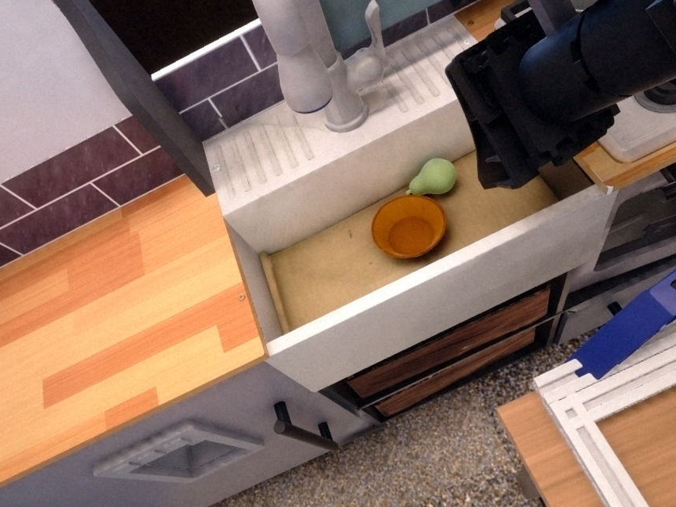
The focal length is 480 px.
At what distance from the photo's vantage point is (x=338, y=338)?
0.455m

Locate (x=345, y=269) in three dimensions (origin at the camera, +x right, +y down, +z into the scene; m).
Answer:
(0.009, 0.018, 0.545)

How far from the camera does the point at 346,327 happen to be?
44.1 centimetres

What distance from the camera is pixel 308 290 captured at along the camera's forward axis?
547 millimetres

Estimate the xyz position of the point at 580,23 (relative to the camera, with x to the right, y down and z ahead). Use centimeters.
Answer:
(13.4, -12.8, 26.6)

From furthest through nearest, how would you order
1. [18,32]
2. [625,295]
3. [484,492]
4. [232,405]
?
1. [484,492]
2. [625,295]
3. [232,405]
4. [18,32]

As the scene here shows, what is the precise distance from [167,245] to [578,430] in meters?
0.407

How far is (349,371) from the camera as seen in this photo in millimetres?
538

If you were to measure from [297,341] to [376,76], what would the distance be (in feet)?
0.866

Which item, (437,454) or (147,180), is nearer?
(147,180)

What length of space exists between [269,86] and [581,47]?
35.0 centimetres

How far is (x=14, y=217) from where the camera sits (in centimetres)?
51.5

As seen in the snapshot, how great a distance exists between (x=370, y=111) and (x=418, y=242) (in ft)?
0.488

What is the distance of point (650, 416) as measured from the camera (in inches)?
12.59

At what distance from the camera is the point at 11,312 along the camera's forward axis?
528mm

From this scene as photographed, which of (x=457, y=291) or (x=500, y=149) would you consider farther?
(x=457, y=291)

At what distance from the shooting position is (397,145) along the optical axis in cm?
51.1
